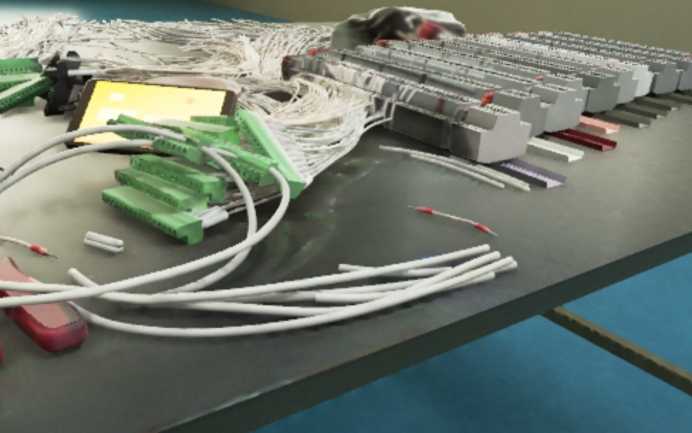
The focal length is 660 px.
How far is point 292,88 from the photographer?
2.529 ft

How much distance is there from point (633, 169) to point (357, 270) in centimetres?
38.0

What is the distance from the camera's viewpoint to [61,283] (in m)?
0.374

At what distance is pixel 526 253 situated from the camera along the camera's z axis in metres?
0.447

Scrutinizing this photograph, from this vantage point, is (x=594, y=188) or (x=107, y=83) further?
(x=107, y=83)

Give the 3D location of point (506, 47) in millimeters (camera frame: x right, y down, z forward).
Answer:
(252, -265, 1040)

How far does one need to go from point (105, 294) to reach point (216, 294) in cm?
5.4

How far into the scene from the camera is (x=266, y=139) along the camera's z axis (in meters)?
0.486

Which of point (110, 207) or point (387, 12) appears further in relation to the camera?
point (387, 12)

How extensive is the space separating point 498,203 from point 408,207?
7.8cm

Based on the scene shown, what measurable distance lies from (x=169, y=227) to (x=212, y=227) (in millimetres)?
39

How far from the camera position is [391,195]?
53.7cm

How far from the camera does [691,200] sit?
569mm

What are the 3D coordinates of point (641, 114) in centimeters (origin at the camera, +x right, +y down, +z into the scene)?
(39.6, -13.7, 87.7)

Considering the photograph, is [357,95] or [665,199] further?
[357,95]

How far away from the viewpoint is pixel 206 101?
2.005 ft

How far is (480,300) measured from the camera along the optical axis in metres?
0.382
